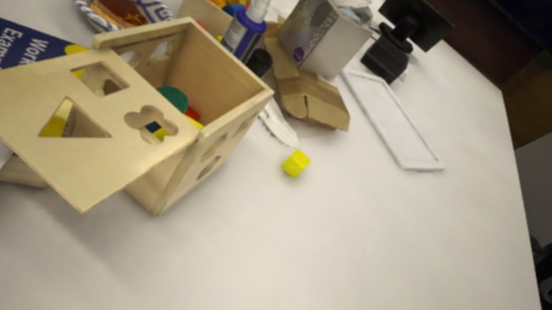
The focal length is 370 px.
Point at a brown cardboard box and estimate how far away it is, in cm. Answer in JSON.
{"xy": [315, 108], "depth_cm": 67.3}
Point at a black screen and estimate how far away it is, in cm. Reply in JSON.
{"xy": [404, 15], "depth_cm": 141.1}
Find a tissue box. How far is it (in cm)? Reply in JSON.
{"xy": [311, 36], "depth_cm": 69.6}
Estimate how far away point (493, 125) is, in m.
1.51
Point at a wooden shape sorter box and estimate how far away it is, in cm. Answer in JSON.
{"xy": [228, 108], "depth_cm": 47.4}
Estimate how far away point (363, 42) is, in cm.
73.6
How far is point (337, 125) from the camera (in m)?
0.70
